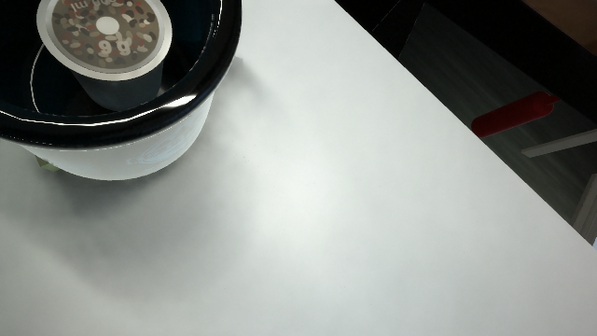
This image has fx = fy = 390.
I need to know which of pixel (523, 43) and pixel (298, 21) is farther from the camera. pixel (523, 43)
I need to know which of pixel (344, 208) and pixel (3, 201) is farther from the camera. pixel (344, 208)
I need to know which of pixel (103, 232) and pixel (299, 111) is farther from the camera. pixel (299, 111)
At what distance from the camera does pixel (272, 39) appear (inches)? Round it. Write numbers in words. ten inches
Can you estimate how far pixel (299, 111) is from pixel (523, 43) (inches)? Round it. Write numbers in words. nine inches
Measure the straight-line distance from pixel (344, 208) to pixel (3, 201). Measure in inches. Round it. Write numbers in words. seven inches
